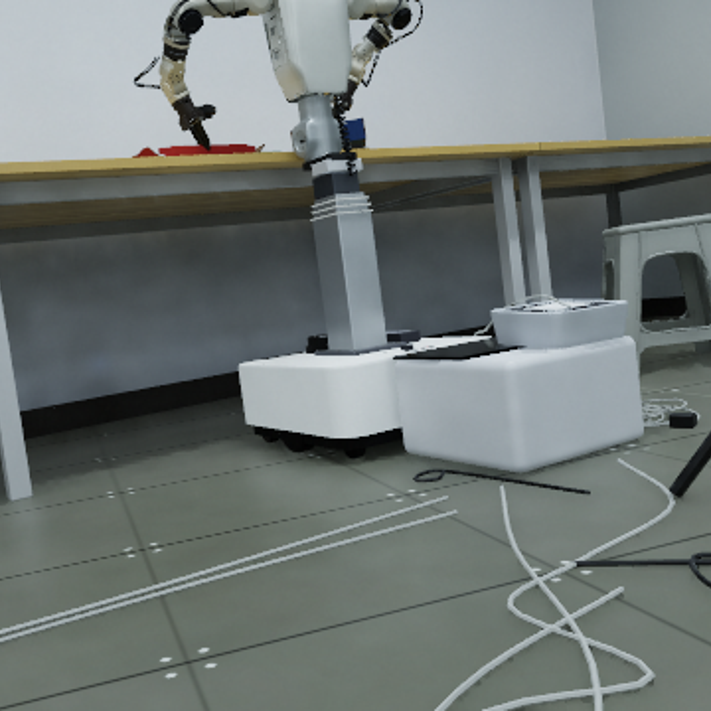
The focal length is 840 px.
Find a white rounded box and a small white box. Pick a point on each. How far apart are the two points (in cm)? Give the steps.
White rounded box: at (439, 407), depth: about 174.3 cm
Small white box: at (526, 318), depth: about 169.3 cm
Gap in the image plane: about 24.7 cm
Depth gap = 174.3 - 169.3 = 5.0 cm
Distance = sqrt(gap in the image plane^2 + depth gap^2) = sqrt(24.7^2 + 5.0^2) = 25.2 cm
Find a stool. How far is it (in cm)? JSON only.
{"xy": [625, 281], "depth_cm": 257.8}
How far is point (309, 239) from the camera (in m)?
3.60
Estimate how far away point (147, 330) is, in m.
3.22
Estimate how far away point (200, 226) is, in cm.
324.9
